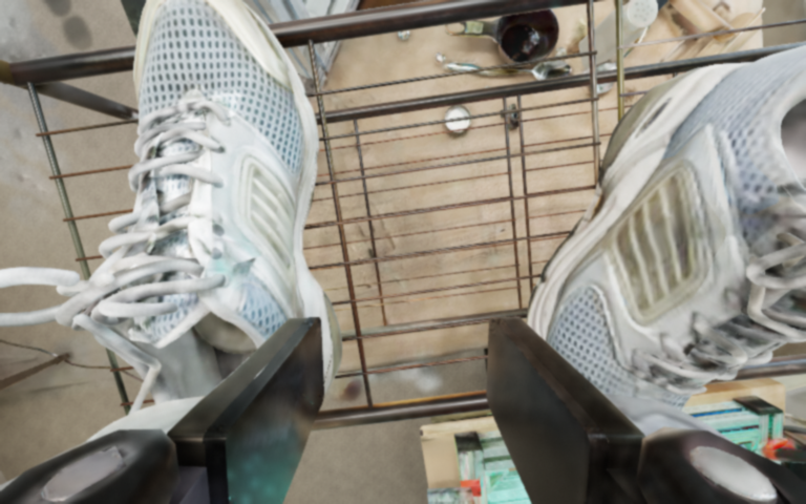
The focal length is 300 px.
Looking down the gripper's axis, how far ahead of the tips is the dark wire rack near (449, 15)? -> Approx. 14.9 centimetres
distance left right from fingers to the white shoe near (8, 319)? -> Left by 12.6 centimetres
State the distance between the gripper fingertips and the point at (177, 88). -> Approx. 18.3 centimetres
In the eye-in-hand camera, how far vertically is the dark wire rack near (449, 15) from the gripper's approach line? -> Up by 16.1 centimetres
